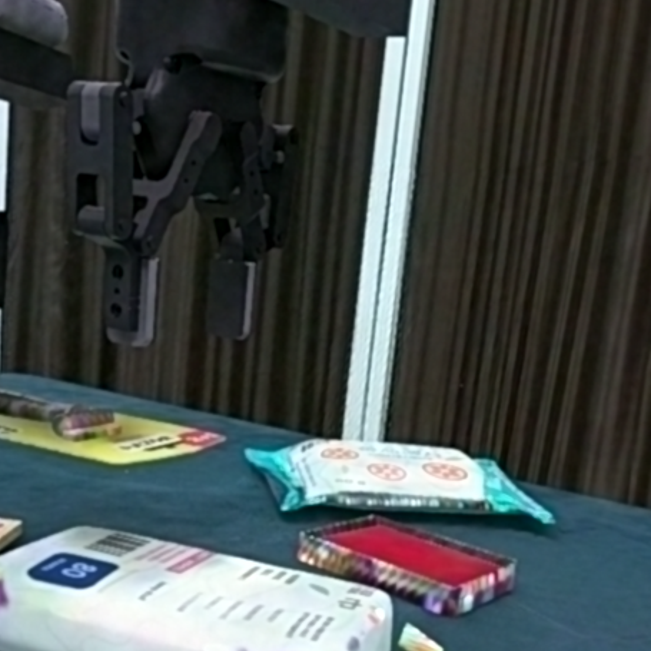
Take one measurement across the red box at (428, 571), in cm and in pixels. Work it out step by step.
Physical span ≈ 13.0 cm
Endpoints: (304, 531), (502, 595)
Span in the image = √((502 - 304)² + (595 - 531)²) = 208 px
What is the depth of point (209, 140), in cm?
44.1
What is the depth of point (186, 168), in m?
0.435
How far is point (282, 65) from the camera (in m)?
0.448
